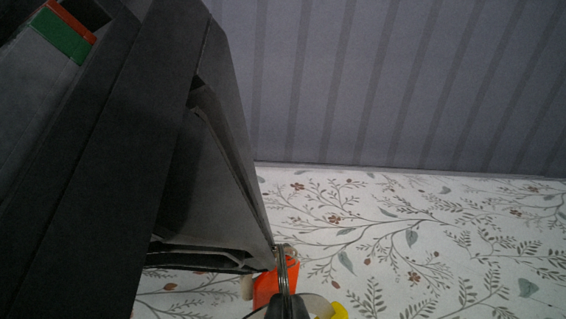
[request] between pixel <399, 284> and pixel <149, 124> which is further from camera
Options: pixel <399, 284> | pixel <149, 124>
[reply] pixel <399, 284>
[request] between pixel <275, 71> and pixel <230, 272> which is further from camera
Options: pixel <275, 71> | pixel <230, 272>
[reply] pixel <275, 71>
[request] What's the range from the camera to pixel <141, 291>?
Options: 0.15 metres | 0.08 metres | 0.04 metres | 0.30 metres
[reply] 0.30 metres
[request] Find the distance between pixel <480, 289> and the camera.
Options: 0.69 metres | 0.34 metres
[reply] 0.34 metres
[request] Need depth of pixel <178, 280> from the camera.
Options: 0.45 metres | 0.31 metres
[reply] 0.31 metres
